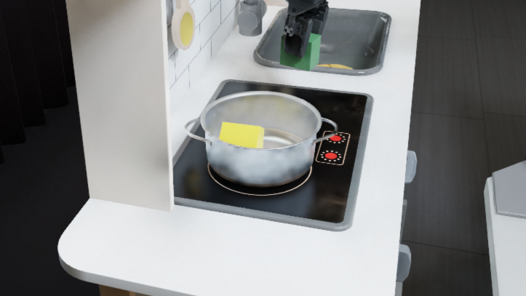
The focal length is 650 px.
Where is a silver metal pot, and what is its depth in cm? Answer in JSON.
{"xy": [282, 117], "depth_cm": 71.8}
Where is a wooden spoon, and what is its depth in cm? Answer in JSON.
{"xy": [180, 14], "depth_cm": 72.2}
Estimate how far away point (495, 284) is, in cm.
70.3
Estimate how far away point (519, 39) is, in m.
2.309
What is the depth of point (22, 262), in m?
1.403
